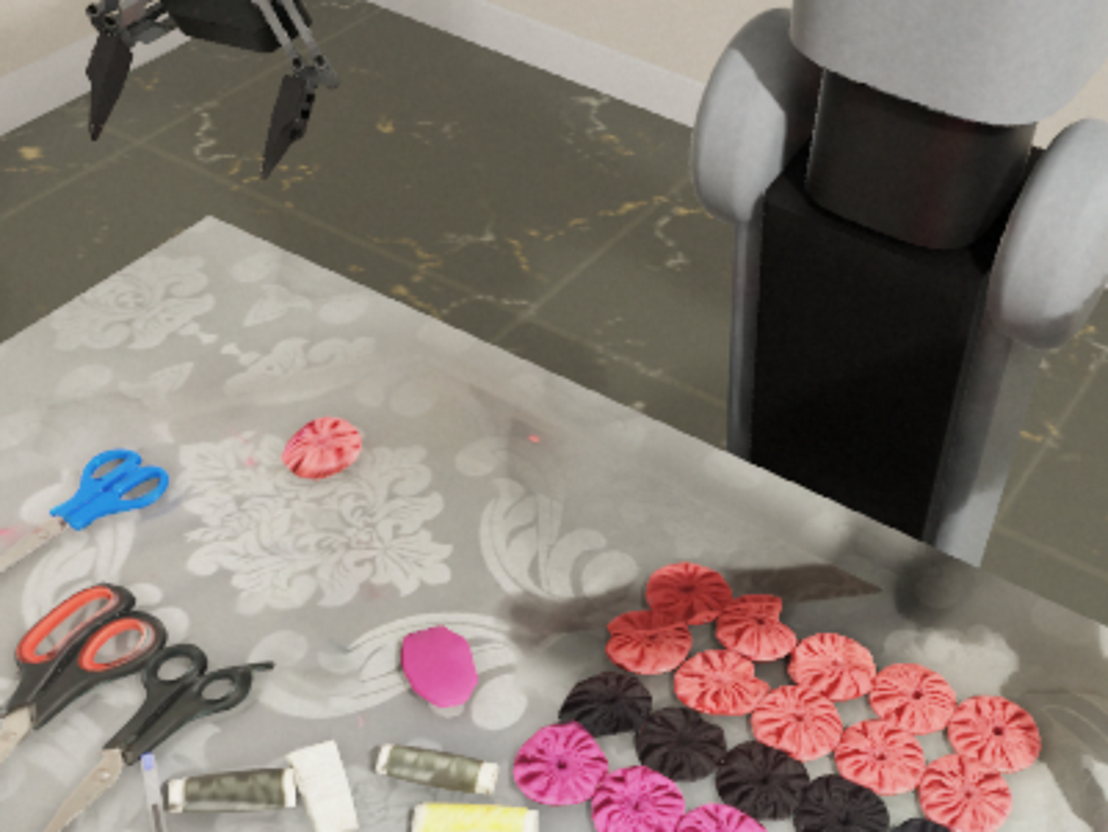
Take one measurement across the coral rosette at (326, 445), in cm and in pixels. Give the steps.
Physical size ≈ 5.1 cm
Opposite edges: (291, 472), (353, 425)
Size in pixels = sqrt((353 - 291)^2 + (472 - 425)^2) = 78 px
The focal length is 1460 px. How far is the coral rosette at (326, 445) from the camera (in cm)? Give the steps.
Depth = focal length * physical size / size in pixels = 1460 * 5.1 / 78 = 95.5 cm
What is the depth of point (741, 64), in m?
0.914
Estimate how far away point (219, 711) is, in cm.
77.0
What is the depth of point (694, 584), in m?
0.859
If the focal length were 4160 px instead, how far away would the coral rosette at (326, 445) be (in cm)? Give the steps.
Depth = focal length * physical size / size in pixels = 4160 * 5.1 / 78 = 272.0 cm
